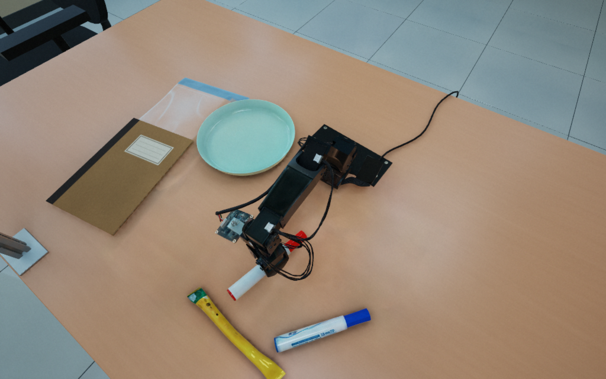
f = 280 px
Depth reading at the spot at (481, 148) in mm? 522
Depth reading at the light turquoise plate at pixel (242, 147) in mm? 524
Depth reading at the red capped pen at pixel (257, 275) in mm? 362
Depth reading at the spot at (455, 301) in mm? 383
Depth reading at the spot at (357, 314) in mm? 363
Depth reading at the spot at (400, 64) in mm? 1817
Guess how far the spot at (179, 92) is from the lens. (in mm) 611
